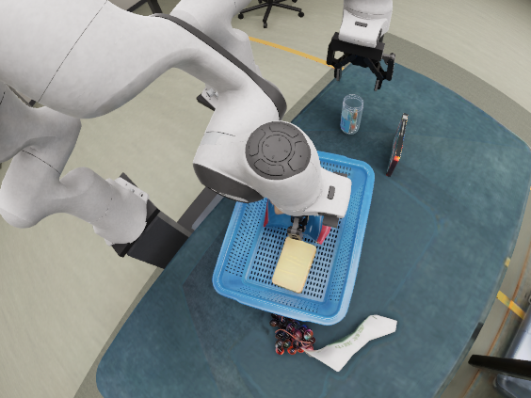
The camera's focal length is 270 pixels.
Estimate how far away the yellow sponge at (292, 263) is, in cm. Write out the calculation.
True size ≈ 7.0 cm
Edges: (278, 259), (309, 270)
Size in the image = √((309 − 278)² + (270 − 259)²) = 33 px
Depth = focal length × true size ÷ size in the image = 270 × 7.0 ÷ 33 = 57.3 cm
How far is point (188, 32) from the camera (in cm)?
22.7
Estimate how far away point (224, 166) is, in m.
0.321
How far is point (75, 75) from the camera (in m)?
0.141
